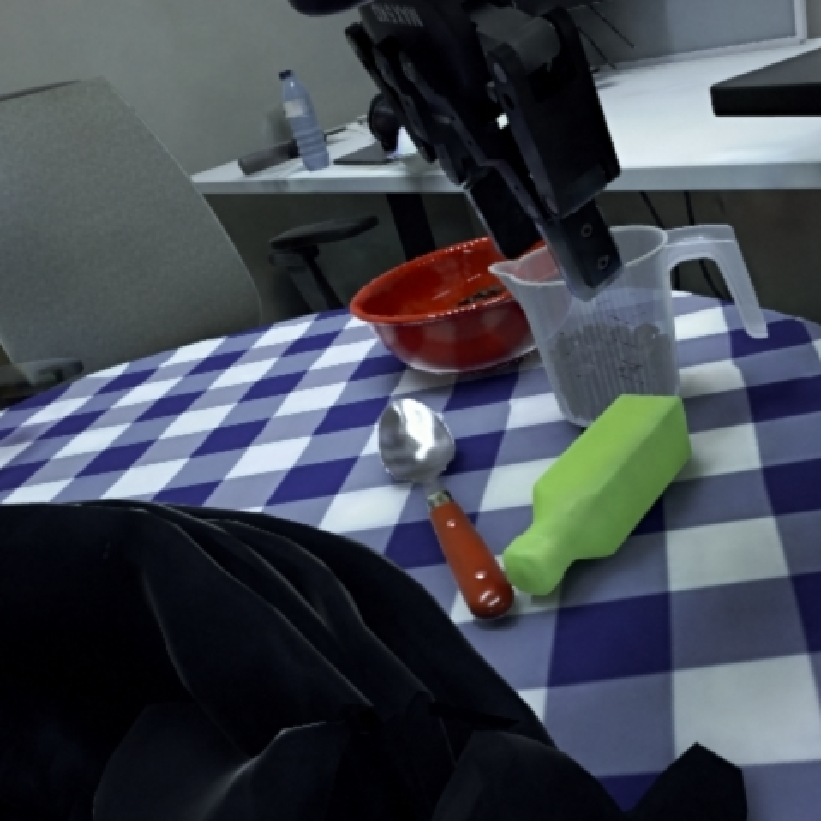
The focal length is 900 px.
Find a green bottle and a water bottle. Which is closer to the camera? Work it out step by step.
Green bottle: at (569, 527), depth ≈ 35.3 cm
Water bottle: at (312, 155), depth ≈ 165.5 cm
Compare the depths: 35.3 < 165.5
Closer: green bottle
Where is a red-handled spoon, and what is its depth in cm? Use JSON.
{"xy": [417, 455], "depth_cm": 48.9}
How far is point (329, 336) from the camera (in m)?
0.75
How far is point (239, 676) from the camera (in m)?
0.20
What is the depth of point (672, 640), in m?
0.31
